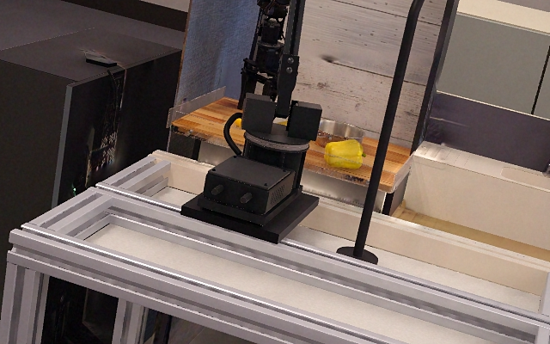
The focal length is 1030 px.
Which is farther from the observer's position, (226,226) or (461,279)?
(461,279)

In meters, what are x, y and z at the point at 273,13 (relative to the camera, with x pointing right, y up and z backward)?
(-0.002, 0.272, -1.760)

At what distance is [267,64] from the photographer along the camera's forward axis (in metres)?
1.801

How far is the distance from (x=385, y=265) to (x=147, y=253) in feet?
1.127

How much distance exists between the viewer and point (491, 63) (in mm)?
2378

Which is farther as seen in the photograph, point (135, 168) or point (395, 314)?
point (135, 168)

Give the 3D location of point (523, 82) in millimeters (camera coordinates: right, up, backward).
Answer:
(573, 207, -2366)

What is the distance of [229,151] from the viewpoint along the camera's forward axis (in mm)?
1768

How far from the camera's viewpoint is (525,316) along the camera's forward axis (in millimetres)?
1291

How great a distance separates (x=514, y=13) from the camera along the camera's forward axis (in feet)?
8.387

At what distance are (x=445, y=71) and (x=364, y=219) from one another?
1082 millimetres

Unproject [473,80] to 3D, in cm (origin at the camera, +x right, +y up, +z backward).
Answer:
(46.5, 21.4, -240.0)

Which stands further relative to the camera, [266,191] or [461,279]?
[461,279]

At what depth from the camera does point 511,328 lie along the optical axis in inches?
49.97

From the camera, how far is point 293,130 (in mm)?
1452

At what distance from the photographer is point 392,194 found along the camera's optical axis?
1.733m

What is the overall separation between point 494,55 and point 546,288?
3.576 ft

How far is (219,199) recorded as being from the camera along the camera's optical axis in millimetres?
1354

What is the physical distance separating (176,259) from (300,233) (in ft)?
0.781

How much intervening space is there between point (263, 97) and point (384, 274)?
30.8cm

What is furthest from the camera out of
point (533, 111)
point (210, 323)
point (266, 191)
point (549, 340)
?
point (533, 111)

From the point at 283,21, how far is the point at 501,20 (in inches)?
31.31

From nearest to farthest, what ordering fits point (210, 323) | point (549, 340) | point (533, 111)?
1. point (210, 323)
2. point (549, 340)
3. point (533, 111)
